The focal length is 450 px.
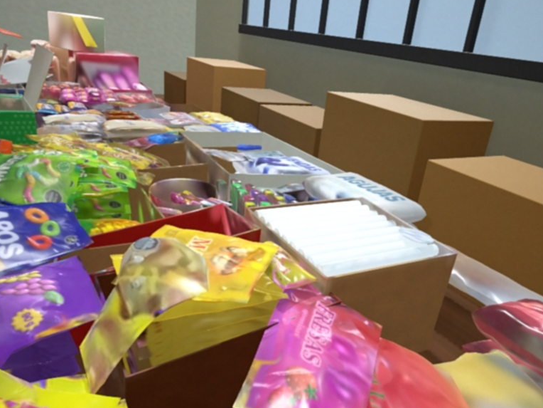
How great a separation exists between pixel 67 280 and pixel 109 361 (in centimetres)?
11.6

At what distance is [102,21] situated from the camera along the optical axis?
1517 millimetres

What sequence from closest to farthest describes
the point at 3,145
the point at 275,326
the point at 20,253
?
the point at 275,326, the point at 20,253, the point at 3,145

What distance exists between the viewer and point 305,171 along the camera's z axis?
0.794 metres

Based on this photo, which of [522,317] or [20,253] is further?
[20,253]

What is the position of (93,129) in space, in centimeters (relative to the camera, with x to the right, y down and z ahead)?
(-36.5, -15.2, 95.9)

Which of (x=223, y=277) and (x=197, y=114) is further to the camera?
(x=197, y=114)

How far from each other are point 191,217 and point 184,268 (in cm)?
19.8

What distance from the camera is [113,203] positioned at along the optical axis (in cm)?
60.8

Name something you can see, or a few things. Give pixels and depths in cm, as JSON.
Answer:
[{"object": "yellow candy bag", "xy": [233, 266], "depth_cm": 38.6}, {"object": "purple gummy bag", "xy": [20, 322], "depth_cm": 33.0}, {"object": "pink candy bag", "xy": [315, 367], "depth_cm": 31.2}]

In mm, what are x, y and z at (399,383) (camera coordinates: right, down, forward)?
(91, 127, 306)

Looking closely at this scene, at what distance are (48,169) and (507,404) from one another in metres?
0.568

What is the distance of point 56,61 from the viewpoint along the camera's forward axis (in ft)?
4.973

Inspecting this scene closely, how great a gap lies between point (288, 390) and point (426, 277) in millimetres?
229

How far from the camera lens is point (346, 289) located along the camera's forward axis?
1.340 ft

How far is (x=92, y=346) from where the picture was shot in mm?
321

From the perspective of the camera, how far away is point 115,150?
77.5 centimetres

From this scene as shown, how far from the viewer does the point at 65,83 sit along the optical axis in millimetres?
1423
